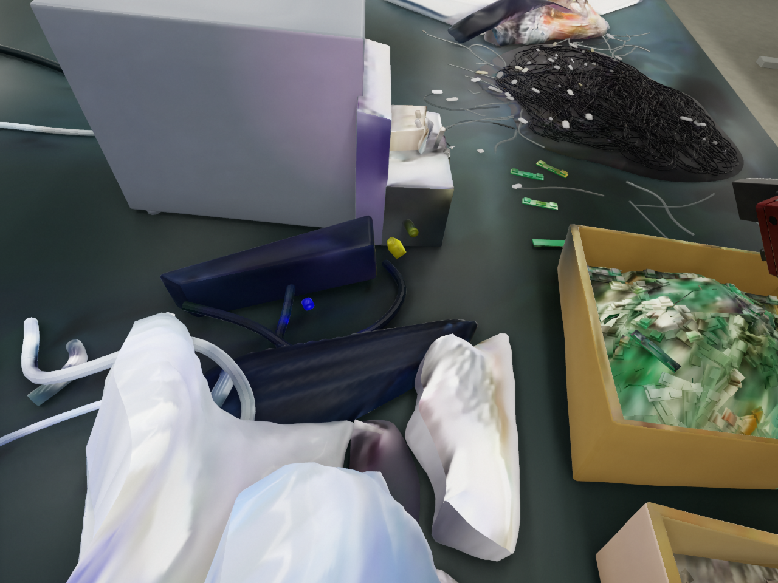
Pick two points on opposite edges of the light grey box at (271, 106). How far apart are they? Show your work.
True size: about 28.0 cm
Edge pixels: (117, 180), (390, 50)
Size in the image = sqrt((390 - 117)^2 + (180 - 50)^2) = 302 px
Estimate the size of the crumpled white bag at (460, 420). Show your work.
True size: about 14.6 cm
Edge pixels: (457, 337), (466, 553)
Size in the image = sqrt((466 - 457)^2 + (553 - 337)^2) = 216 px
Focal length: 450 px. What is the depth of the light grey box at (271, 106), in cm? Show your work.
Distance = focal length * true size / size in the image = 450 * 28.0 / 302 = 41.7 cm
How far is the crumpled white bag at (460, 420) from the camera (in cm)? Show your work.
Distance = focal length * true size / size in the image = 450 * 14.6 / 216 = 30.4 cm
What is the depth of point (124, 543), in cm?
18.1
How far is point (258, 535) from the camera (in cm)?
13.1
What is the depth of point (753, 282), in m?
0.423
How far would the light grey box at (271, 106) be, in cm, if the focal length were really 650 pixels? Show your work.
Distance = focal length * true size / size in the image = 650 * 28.0 / 302 = 60.3 cm
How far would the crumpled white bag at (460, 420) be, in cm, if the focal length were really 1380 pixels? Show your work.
Distance = focal length * true size / size in the image = 1380 * 14.6 / 216 = 93.3 cm
